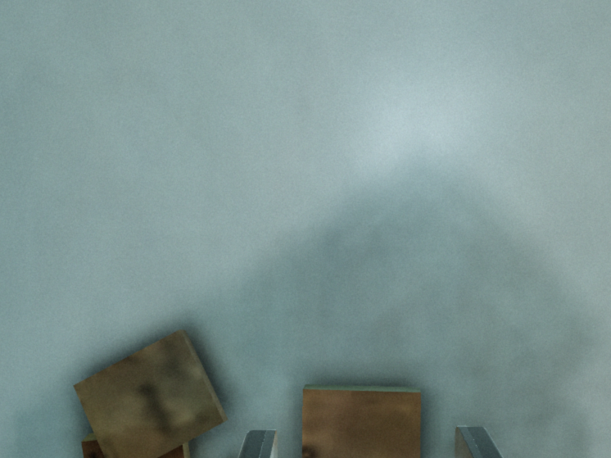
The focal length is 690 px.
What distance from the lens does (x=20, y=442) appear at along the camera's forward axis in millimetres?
175

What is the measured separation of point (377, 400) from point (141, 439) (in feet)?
0.182

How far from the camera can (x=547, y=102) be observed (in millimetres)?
163

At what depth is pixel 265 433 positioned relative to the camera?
0.137 m

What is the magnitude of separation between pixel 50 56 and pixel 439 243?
0.342 feet

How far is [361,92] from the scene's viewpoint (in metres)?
0.165

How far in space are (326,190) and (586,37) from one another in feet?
0.238

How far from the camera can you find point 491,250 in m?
0.167

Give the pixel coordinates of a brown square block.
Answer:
(339,435)

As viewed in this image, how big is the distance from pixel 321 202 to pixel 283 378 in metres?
0.045

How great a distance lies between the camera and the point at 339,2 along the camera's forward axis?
0.164 m

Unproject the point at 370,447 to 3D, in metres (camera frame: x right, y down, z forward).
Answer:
(0.015, 0.052, 0.163)

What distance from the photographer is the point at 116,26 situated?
16.6cm

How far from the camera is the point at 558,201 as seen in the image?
0.165 m

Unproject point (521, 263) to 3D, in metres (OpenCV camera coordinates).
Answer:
(0.053, 0.008, 0.166)
